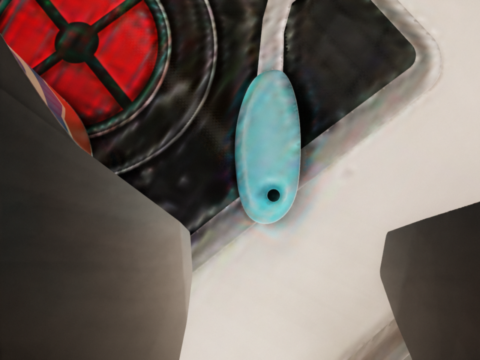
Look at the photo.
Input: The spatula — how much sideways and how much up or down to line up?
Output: Left: 1 mm / up: 12 mm
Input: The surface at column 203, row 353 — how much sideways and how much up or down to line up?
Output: Left: 21 mm / down: 56 mm
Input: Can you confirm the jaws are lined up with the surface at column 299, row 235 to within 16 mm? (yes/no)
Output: No
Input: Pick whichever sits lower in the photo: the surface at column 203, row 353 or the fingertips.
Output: The surface at column 203, row 353
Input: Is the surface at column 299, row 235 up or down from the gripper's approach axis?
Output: Down
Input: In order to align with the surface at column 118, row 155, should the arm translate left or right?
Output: Left
